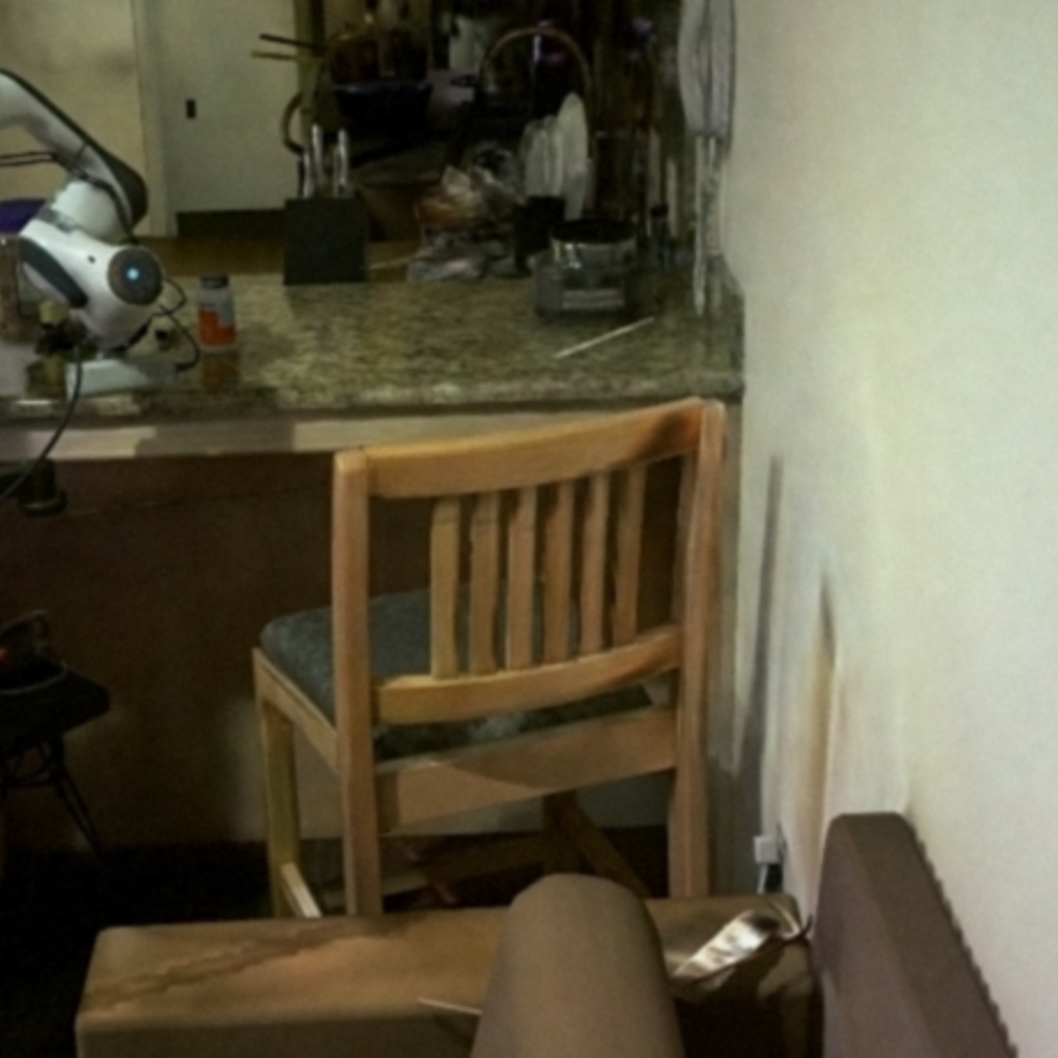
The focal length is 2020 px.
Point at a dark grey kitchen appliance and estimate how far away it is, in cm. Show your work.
Position in the image: (602, 257)
Endpoints: (533, 270), (652, 270)
Span in the image = 652 - 533 = 119 px
True span ≈ 16.9 cm
Distance = focal length · true span / span in the image = 2020 · 16.9 / 119 = 286.9 cm
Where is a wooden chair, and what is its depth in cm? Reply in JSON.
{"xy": [568, 718], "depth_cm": 253.7}
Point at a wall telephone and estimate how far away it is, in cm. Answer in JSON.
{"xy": [724, 33], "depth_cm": 264.7}
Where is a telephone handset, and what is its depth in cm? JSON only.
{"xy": [685, 35], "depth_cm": 265.3}
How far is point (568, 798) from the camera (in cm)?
305.3
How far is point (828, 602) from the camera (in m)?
2.164
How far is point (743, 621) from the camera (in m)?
2.748
